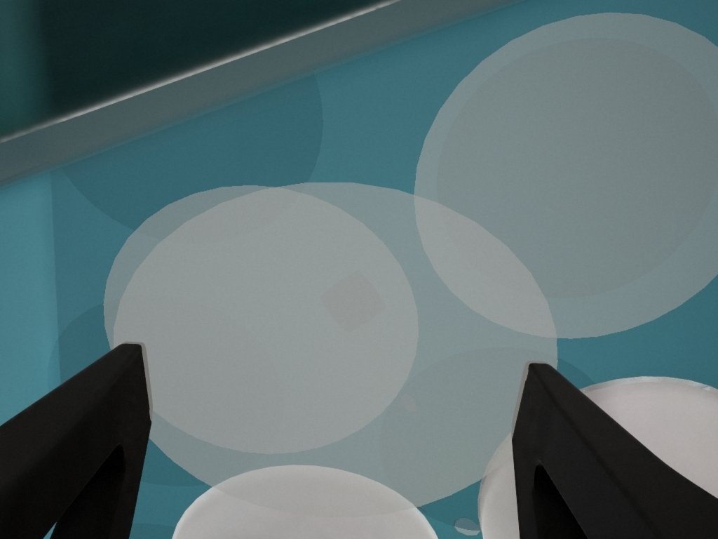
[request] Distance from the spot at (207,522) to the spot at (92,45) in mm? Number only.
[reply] 140
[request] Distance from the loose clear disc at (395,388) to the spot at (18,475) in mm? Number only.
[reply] 55
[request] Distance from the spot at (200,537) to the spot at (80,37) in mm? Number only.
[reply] 141
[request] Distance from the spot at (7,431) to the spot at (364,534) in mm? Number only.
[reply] 102
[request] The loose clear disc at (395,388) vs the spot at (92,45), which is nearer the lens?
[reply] spot at (92,45)
